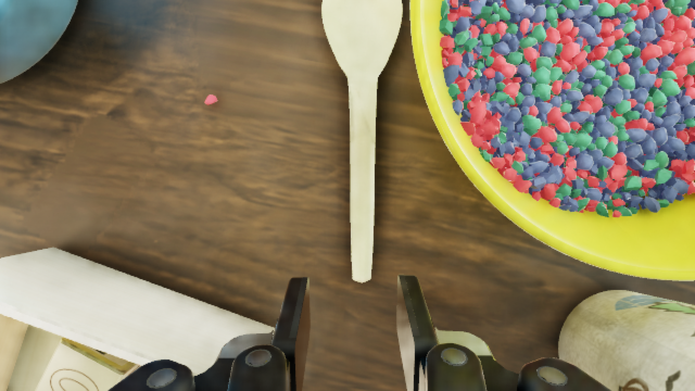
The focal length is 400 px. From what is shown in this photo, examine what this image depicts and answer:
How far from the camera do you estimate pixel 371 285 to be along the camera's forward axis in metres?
0.198

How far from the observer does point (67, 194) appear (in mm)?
201

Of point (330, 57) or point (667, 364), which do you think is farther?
point (330, 57)

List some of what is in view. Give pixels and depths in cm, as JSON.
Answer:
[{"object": "gravel", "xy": [602, 22], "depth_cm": 17.3}, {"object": "yellow bowl", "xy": [641, 246], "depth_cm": 14.1}, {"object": "spoon", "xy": [378, 24], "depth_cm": 19.2}]

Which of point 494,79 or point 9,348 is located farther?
point 9,348

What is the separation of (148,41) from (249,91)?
5.6cm

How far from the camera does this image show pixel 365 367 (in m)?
0.199

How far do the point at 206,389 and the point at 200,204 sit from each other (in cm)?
12.6

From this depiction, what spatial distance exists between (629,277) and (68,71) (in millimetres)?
293

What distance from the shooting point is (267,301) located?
7.87 inches

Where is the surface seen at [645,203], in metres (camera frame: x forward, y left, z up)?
(0.160, -0.119, -0.003)

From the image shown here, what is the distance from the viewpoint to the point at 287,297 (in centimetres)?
11.8

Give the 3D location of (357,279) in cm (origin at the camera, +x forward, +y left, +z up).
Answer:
(19.4, -0.5, -4.1)

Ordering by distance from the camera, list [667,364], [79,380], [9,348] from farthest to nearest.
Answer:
[9,348]
[79,380]
[667,364]

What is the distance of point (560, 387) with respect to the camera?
7.9 centimetres

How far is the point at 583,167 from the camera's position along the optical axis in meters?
0.164

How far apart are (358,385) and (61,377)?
129 mm

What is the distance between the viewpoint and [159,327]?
0.161m
